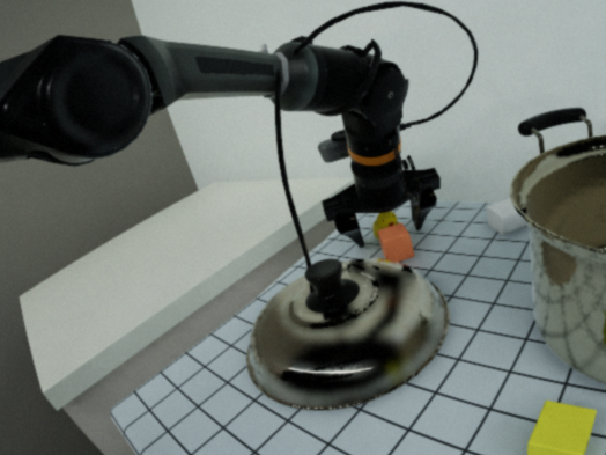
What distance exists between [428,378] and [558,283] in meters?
0.130

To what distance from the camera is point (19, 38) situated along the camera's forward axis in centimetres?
78.2

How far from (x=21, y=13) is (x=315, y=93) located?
3.259ft

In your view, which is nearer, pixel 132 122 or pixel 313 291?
pixel 132 122

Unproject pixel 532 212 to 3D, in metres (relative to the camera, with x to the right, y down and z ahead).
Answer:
(0.187, -0.012, 0.293)

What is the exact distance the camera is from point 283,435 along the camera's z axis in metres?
0.292

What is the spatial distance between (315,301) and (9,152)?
28.1 centimetres

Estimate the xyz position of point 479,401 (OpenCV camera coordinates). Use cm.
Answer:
(12.7, 12.8, 25.7)

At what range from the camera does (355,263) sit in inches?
16.93

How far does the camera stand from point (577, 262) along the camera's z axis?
0.654 ft

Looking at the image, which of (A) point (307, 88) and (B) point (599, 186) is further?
(B) point (599, 186)

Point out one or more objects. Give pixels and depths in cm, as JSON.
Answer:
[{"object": "silver pot lid", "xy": [391, 328], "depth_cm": 31.9}, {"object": "yellow block", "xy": [554, 424], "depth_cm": 18.2}, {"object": "orange block", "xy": [403, 249], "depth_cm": 47.0}]

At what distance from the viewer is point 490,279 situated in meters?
0.380

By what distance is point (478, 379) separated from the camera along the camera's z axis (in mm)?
276

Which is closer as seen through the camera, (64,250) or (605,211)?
(605,211)

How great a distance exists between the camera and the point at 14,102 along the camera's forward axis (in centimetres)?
15.1

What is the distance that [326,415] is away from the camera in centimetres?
30.0

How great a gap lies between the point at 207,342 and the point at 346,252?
8.58 inches
